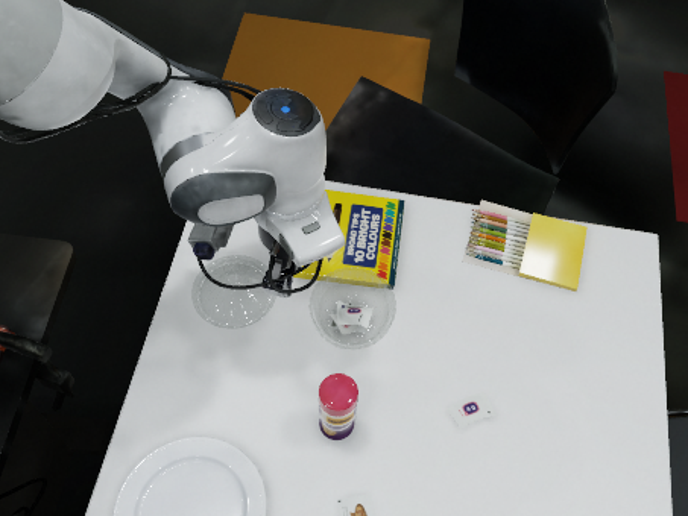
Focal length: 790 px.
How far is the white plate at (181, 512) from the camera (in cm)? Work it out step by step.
Real size ≈ 19.0 cm
Opposite edges: (112, 514), (265, 514)
Apparent size = 265 − 112 = 153 px
Distance = focal length × real size / apparent size = 790 × 19.0 / 153 = 98.1 cm
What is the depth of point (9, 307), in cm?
113.4
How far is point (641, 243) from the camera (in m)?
1.296
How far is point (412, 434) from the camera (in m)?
1.089
